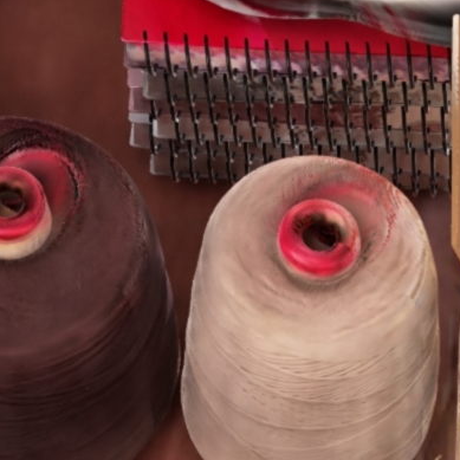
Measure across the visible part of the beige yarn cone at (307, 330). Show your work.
True size ≈ 10.6 cm
Edge pixels: (188, 319), (439, 344)
Apparent size = √((439 - 188)² + (344 - 319)²) = 252 px
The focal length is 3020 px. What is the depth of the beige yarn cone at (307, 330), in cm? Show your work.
Depth = focal length · true size / apparent size = 3020 · 10.6 / 252 = 127.0 cm
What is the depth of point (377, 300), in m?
1.221
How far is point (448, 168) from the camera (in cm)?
139.7
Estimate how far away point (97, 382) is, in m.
1.260
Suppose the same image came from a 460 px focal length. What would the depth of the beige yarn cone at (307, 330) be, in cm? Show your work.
Depth = focal length · true size / apparent size = 460 · 10.6 / 252 = 19.3 cm
